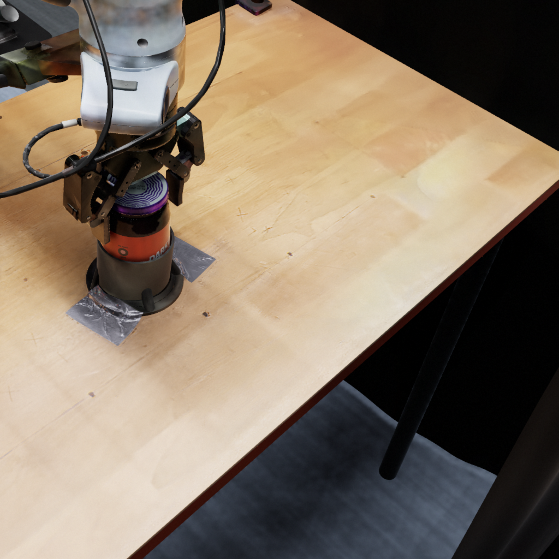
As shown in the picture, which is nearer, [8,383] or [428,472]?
[8,383]

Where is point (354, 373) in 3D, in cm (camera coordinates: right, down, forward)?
(17.2, 21.6, 186.6)

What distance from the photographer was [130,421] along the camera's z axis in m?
0.78

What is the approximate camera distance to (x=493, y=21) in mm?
1194

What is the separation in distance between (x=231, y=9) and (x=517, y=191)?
1.840ft

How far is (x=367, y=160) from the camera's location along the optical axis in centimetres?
109.7

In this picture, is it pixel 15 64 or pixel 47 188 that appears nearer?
pixel 15 64

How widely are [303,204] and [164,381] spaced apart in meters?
0.32

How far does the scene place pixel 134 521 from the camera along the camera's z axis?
707mm

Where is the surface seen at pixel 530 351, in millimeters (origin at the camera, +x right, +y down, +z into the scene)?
(464, 134, 1507)

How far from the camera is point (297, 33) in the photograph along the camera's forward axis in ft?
4.26

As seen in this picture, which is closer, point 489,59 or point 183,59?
point 183,59

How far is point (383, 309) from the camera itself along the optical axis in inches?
35.99

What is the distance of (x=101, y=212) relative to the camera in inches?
30.14

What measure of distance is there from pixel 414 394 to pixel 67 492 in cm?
93.2

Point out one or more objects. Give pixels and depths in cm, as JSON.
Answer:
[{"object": "dark grey jar holder", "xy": [139, 293], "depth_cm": 85.8}]

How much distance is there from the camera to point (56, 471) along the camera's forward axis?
0.73m

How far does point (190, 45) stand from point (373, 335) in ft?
1.95
